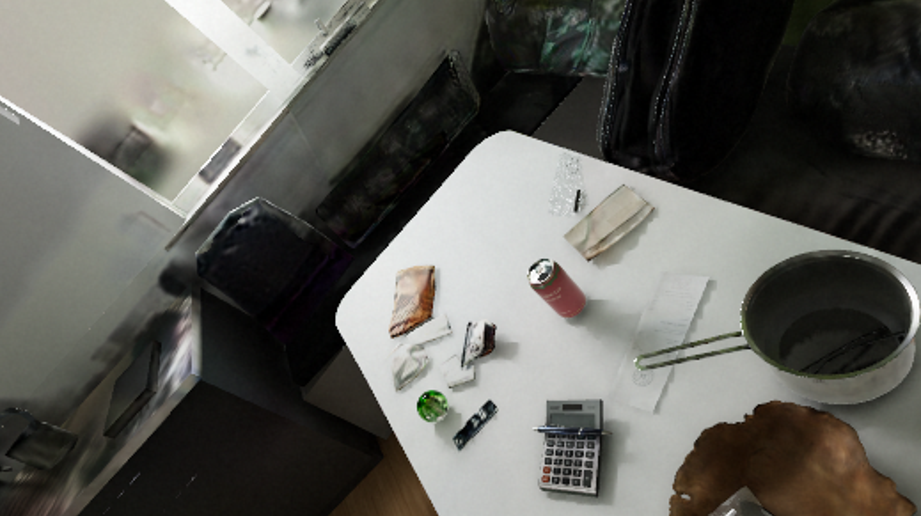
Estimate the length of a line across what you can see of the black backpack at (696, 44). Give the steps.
Real span ≈ 34.1 cm
Edge pixels: (621, 19), (769, 69)
Span in the image = sqrt((769 - 621)^2 + (69 - 19)^2) = 156 px
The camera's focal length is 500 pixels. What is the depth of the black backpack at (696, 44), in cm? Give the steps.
Distance from the camera = focal length * real span / span in the image = 500 * 34.1 / 156 = 109.3 cm
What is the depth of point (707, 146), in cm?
109.3
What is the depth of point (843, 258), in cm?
61.2
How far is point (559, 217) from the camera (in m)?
1.133
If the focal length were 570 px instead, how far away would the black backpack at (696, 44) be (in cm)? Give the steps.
Distance from the camera = focal length * real span / span in the image = 570 * 34.1 / 156 = 124.6 cm
